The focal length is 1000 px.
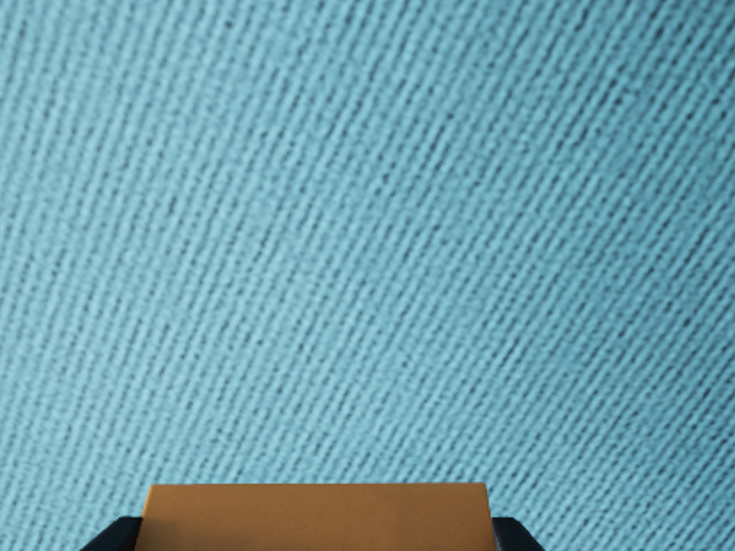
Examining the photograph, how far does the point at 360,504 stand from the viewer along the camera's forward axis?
0.12m

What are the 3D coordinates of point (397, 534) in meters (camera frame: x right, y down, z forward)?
(0.003, 0.029, 0.112)

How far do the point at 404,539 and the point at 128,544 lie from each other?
0.099 feet

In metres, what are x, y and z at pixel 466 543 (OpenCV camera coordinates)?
(0.011, 0.030, 0.111)

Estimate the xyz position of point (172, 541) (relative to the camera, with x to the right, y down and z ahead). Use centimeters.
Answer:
(-2.2, 3.0, 11.2)

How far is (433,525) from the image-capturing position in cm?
11.4

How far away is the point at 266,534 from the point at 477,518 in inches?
0.95

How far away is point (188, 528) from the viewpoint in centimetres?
11.3

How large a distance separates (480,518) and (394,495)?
1.1 centimetres

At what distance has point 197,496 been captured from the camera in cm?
11.8

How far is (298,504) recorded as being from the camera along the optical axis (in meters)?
0.12

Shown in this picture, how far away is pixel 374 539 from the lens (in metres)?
0.11

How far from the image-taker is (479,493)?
0.388ft

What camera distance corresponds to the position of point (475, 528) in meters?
0.11

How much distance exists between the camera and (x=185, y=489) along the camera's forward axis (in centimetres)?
11.9
